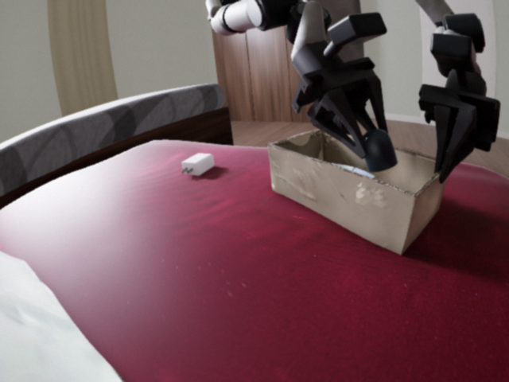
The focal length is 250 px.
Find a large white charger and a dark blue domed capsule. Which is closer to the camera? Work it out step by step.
Large white charger: at (195, 167), depth: about 44.2 cm
Dark blue domed capsule: at (384, 153), depth: about 23.9 cm
Compare the depths: 23.9 < 44.2
Closer: dark blue domed capsule
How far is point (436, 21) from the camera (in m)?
0.405
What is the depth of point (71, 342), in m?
0.129
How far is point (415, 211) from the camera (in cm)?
19.7
